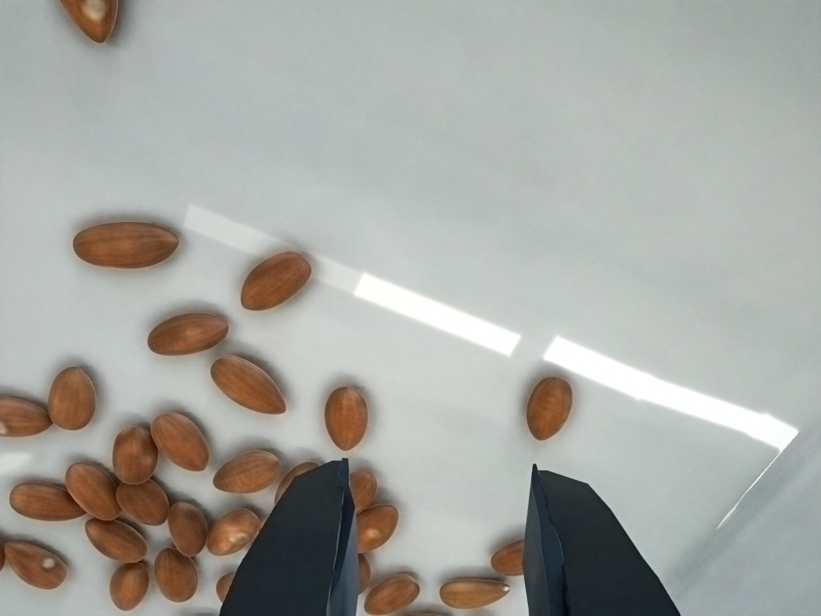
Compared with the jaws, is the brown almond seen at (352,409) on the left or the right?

I'm going with left.

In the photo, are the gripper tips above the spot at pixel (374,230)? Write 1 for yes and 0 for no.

0.

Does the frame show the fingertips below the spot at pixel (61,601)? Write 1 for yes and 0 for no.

0.

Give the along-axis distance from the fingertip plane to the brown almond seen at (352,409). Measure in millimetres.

Approx. 42 millimetres.

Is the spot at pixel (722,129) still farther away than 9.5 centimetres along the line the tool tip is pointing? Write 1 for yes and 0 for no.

0

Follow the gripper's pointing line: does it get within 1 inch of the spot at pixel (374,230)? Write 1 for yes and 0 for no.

0

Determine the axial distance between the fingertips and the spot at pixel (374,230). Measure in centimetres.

The spot at pixel (374,230): 4.8 centimetres.

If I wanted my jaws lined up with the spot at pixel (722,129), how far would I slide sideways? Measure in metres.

For the spot at pixel (722,129): 0.061 metres to the right.

